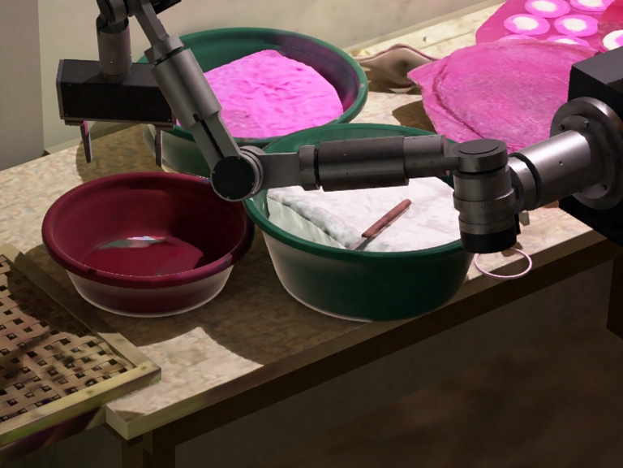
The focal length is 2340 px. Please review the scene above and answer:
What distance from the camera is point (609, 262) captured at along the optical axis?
4.863m

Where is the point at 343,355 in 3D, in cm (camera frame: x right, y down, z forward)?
(4.7, 17.8, 343.5)

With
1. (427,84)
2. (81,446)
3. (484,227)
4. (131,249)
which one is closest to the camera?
(484,227)

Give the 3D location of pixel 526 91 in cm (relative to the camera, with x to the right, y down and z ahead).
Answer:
(35.0, -23.2, 381.6)

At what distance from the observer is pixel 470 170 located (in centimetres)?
302.7

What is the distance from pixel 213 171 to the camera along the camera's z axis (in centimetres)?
306.2

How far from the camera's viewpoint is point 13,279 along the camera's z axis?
3.419m

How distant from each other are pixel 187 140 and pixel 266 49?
0.343 m

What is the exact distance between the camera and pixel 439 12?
4214 mm

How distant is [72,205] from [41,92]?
307mm

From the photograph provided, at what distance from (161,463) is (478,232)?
60.8cm

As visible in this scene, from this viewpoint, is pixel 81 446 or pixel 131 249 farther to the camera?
pixel 81 446

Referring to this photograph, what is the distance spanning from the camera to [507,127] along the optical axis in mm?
3713

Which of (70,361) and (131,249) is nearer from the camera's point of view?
(70,361)

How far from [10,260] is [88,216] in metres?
0.141

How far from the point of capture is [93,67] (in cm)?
315.7

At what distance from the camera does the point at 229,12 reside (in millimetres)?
3899
